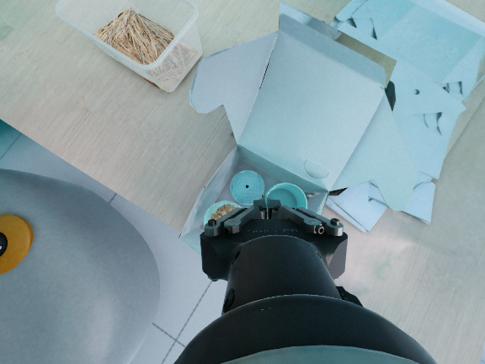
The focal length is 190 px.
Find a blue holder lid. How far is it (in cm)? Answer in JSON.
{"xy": [249, 188], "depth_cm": 26.6}
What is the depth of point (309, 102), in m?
0.207
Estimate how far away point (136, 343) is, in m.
0.396
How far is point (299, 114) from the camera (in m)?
0.209
